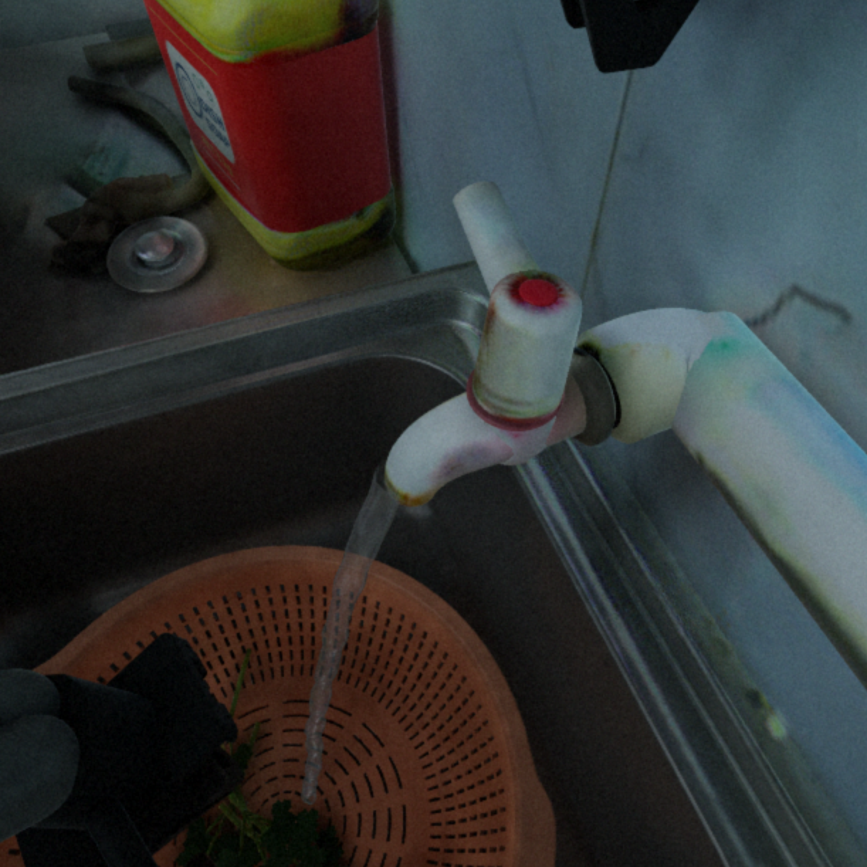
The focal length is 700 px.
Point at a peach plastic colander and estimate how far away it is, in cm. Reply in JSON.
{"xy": [236, 572], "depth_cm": 44.4}
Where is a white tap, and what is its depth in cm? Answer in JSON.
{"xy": [527, 365], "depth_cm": 18.1}
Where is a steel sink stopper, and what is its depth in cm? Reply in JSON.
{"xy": [170, 243], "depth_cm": 61.1}
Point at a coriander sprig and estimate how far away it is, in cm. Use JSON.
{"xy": [240, 863], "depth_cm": 36.9}
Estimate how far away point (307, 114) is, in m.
0.507
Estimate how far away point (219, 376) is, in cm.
43.0
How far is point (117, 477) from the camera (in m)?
0.442
